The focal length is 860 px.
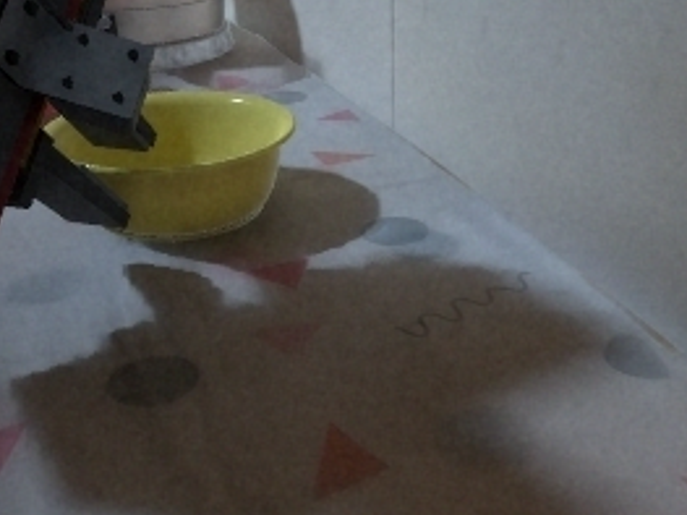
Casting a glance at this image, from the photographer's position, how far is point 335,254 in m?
0.384

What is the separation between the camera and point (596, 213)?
0.394 meters

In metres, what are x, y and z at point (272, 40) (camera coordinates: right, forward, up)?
(-0.057, 0.753, 0.180)

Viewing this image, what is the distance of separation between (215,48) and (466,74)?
0.292 meters

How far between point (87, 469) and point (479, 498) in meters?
0.117

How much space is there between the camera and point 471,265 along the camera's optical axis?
370 mm

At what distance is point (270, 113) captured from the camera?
1.457ft

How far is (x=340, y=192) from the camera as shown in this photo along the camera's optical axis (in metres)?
0.450

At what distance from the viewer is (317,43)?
2.177ft

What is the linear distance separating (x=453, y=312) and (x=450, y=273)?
1.32 inches

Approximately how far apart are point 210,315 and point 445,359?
0.096 m

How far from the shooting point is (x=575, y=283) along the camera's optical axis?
0.352 m

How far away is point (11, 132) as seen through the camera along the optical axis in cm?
28.7

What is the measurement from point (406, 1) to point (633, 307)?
241 mm

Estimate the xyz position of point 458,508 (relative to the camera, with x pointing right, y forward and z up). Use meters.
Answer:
(0.032, 0.236, -0.070)

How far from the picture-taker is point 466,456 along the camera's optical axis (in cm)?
25.6

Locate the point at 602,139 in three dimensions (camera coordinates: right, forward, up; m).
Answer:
(0.115, 0.381, 0.051)
